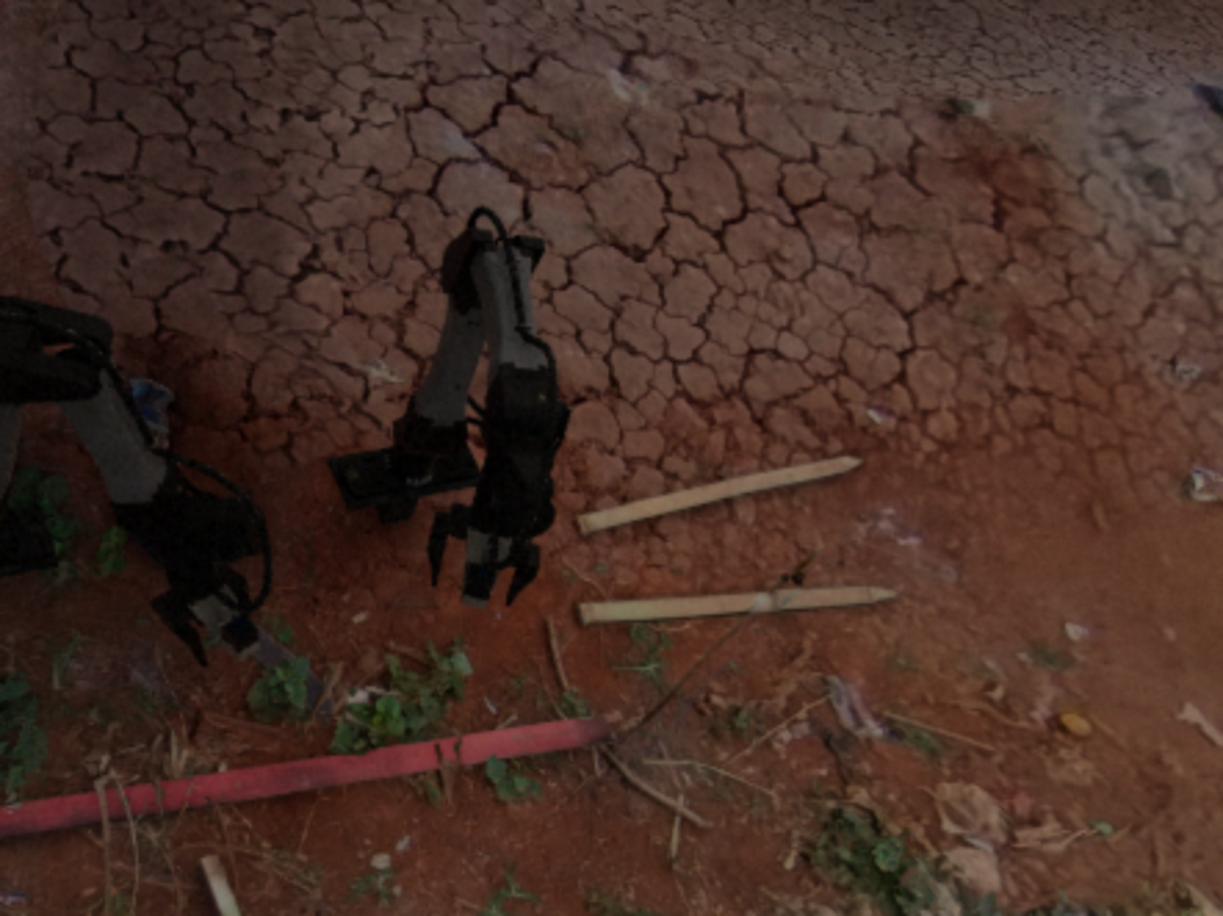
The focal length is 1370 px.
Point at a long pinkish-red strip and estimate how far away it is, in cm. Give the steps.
Pixel: (482, 745)
Opposite edges: (127, 802), (611, 729)
Apparent size = √((611 − 127)² + (802 − 729)²) = 489 px
Real size ≈ 65.6 cm
Depth = focal length × real size / apparent size = 1370 × 65.6 / 489 = 183.8 cm
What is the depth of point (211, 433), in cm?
198.1
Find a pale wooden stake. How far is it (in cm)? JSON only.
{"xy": [753, 604], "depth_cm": 222.0}
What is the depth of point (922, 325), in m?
2.74
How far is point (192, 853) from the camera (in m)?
1.63
